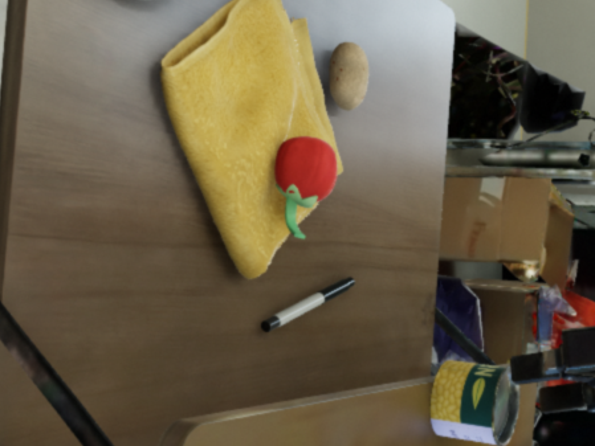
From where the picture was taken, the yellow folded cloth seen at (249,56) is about 28.9 inches away.
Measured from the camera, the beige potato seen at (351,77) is 33.4 inches away.
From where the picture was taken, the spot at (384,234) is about 38.7 inches away.
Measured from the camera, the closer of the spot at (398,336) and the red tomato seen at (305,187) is the red tomato seen at (305,187).
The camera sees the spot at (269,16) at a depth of 29.7 inches.
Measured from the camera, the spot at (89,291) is 24.7 inches away.
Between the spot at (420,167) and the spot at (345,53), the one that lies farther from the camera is the spot at (420,167).
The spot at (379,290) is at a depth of 38.5 inches.
